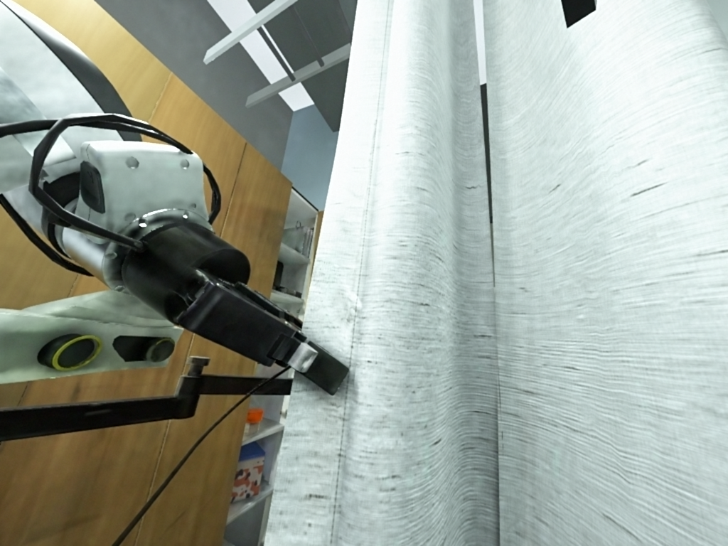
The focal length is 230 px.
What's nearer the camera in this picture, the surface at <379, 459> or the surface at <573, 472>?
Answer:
surface at <379, 459>
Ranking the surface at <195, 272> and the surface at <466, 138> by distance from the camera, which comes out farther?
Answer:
surface at <466, 138>
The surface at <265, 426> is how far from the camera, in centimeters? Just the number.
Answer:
125.5
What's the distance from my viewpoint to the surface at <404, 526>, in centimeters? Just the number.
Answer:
14.7
